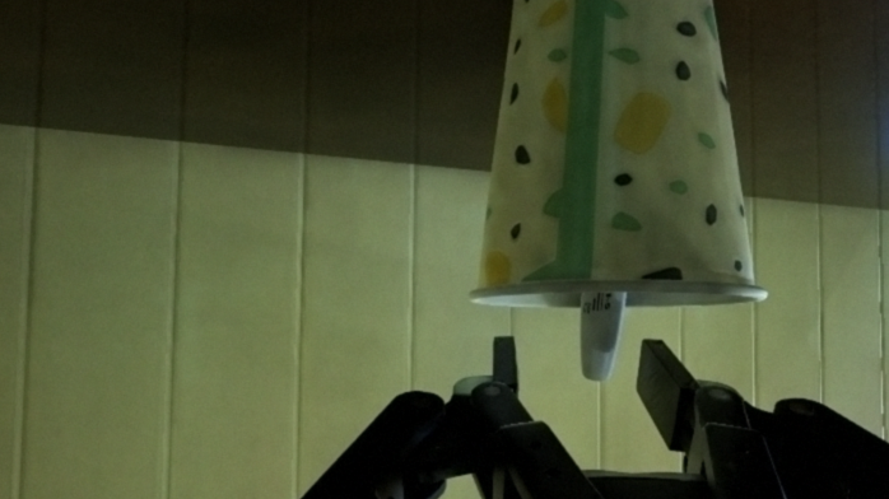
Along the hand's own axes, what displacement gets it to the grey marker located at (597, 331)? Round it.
right by 0.01 meters, then up by 0.01 meters, then forward by 0.01 meters

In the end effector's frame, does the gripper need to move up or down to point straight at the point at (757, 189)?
up

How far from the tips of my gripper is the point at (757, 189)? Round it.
approx. 0.33 meters

